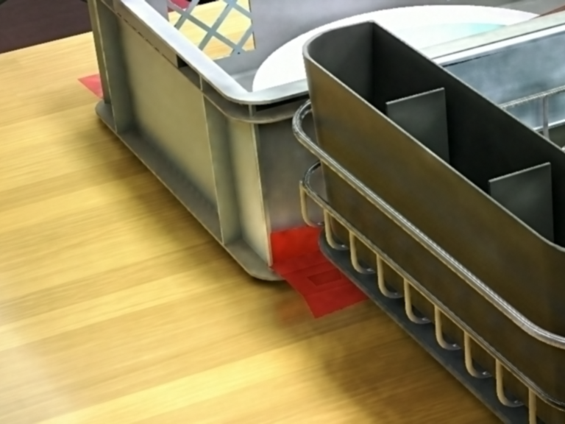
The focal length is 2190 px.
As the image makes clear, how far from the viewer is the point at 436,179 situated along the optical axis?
1.060 metres

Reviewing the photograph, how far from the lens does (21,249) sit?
134.1 centimetres

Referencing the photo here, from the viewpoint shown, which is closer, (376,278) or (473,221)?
(473,221)

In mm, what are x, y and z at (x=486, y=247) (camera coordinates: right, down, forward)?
(96, 17, 1033)

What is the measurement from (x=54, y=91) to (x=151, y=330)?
34.4cm

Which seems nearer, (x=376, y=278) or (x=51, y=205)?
(x=376, y=278)

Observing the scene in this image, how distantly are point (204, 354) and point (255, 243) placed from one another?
0.103 m

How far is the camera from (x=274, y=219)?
50.12 inches

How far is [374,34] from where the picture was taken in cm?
120.9

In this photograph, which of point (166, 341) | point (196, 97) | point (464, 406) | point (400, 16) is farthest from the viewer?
point (400, 16)

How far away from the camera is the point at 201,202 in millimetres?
1364

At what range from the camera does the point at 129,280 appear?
129.8cm

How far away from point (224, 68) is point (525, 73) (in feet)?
0.992

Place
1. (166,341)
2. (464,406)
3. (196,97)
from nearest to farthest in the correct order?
1. (464,406)
2. (166,341)
3. (196,97)

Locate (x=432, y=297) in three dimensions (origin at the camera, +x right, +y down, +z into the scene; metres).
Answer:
(0.075, 0.042, 1.087)

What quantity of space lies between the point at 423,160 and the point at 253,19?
471 mm

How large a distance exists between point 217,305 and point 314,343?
0.074 meters

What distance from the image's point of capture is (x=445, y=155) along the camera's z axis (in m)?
1.144

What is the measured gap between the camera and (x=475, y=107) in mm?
1122

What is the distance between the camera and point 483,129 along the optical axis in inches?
44.07

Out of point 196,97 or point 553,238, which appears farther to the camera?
point 196,97

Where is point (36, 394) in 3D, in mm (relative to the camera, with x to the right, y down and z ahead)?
(-134, 99, 1195)
